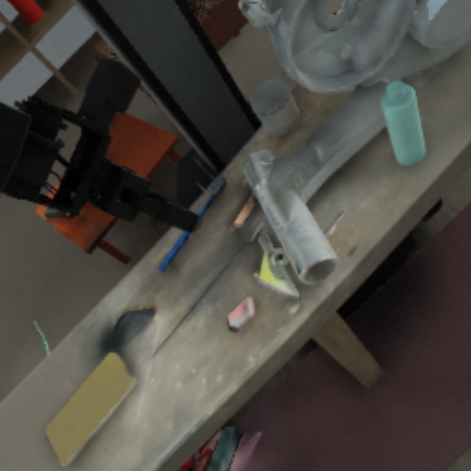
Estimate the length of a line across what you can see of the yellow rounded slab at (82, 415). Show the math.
Actual size ≈ 15.3 cm
Edges: (53, 450), (126, 365)
Apparent size = √((126 − 53)² + (450 − 365)²) = 112 px
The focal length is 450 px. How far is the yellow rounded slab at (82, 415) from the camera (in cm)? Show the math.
Depth = focal length × actual size / apparent size = 450 × 15.3 / 112 = 61.5 cm
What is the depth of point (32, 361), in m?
1.689
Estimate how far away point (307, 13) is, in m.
0.501
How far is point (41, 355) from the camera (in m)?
1.679
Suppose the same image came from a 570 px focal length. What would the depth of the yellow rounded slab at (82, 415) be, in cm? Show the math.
Depth = focal length × actual size / apparent size = 570 × 15.3 / 112 = 77.9 cm
